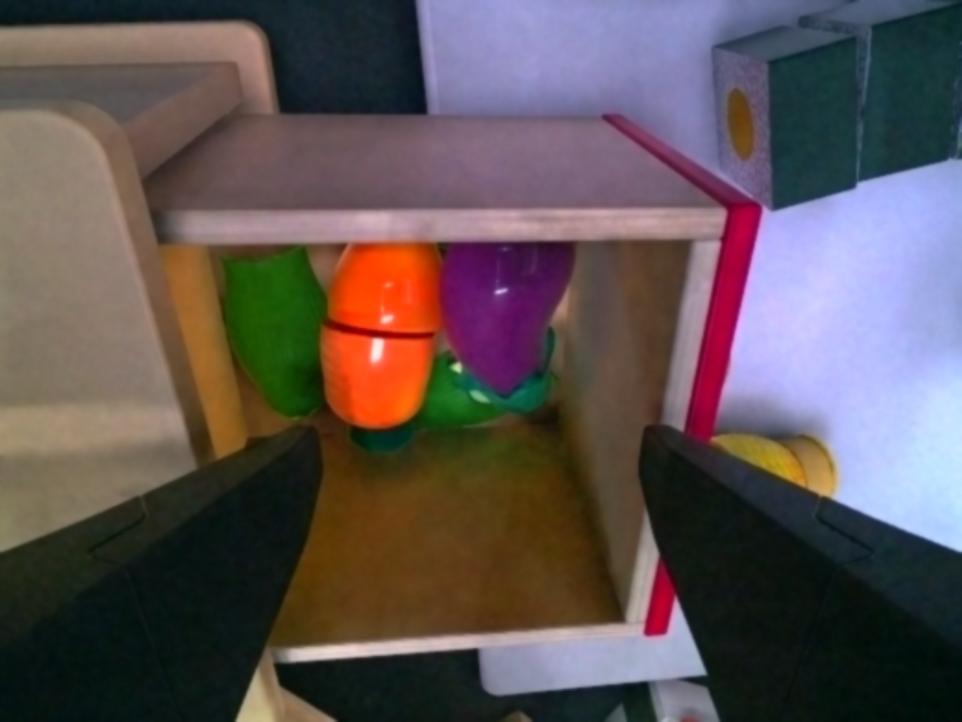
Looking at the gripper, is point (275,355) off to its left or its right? Left.
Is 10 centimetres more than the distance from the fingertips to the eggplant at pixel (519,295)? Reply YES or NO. YES.
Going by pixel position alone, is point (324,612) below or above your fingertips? Below.
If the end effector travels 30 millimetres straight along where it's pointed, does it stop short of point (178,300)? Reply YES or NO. YES.
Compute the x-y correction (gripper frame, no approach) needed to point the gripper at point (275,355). Left: 6.3 centimetres; down: 2.9 centimetres.
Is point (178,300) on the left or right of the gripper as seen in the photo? Left.
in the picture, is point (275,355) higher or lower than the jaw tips Higher.
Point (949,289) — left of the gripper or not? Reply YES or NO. NO.
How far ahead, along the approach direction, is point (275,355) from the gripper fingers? Roughly 8.4 centimetres.
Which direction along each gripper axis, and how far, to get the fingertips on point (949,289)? Right: 15.9 centimetres; down: 2.0 centimetres; forward: 11.4 centimetres.
